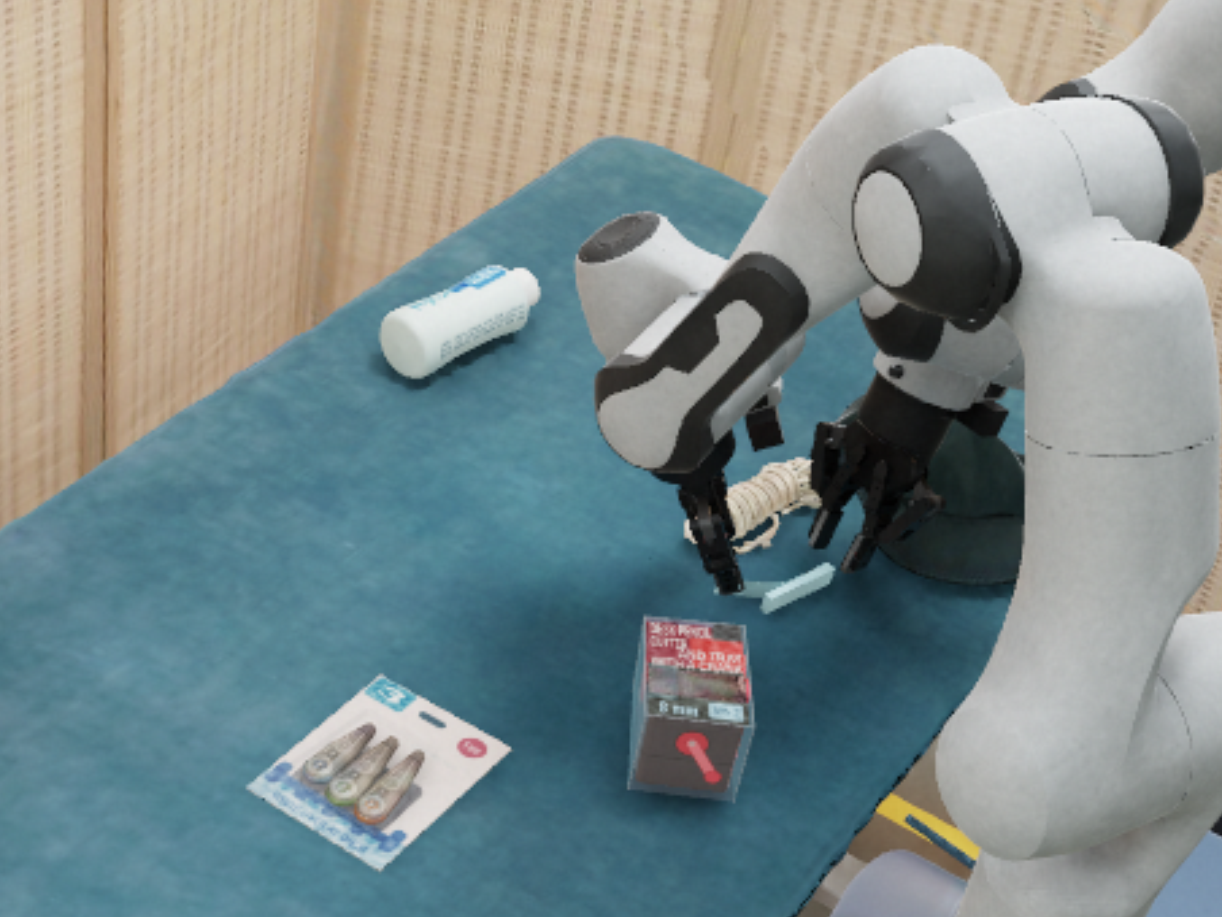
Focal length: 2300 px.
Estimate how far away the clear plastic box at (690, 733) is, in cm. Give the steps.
True size: about 13.8 cm
Edge pixels: (685, 794), (701, 622)
Size in pixels = sqrt((701 - 685)^2 + (794 - 622)^2) = 173 px
Depth = focal length * true size / size in pixels = 2300 * 13.8 / 173 = 183.5 cm
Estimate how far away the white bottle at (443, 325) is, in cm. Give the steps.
True size: about 15.3 cm
Edge pixels: (384, 355), (521, 286)
Size in pixels = sqrt((521 - 384)^2 + (355 - 286)^2) = 153 px
Depth = focal length * true size / size in pixels = 2300 * 15.3 / 153 = 230.0 cm
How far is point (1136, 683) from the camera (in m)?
1.310
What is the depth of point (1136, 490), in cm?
128.6
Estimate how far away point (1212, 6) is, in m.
1.573
